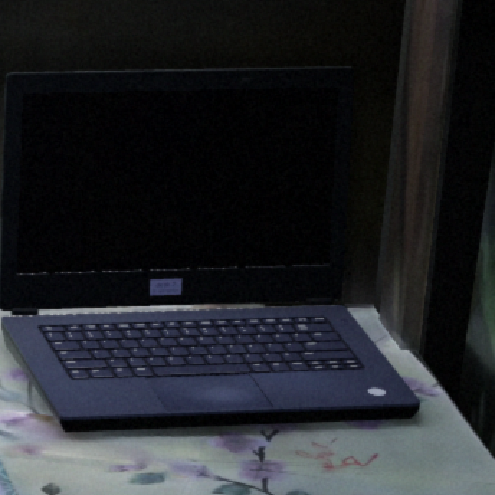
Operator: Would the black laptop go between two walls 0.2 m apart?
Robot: No
